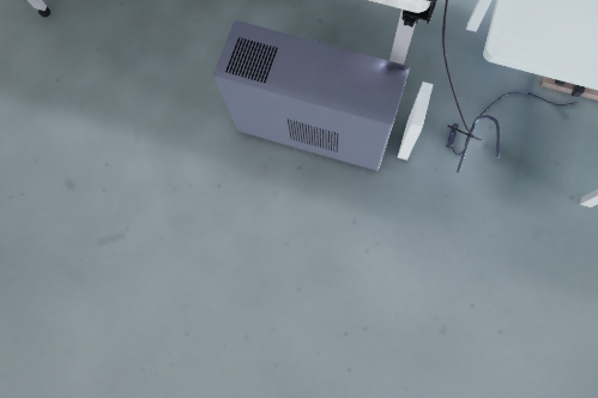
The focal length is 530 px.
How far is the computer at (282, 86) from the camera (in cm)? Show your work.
Physical size ≈ 50.0 cm
Edges: (215, 67), (395, 119)
Apparent size = √((395 − 215)² + (119 − 67)²) = 187 px
Depth = focal length × physical size ÷ apparent size = 530 × 50.0 ÷ 187 = 141.7 cm
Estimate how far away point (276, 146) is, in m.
1.807
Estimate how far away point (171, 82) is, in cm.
187.8
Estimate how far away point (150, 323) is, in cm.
166.4
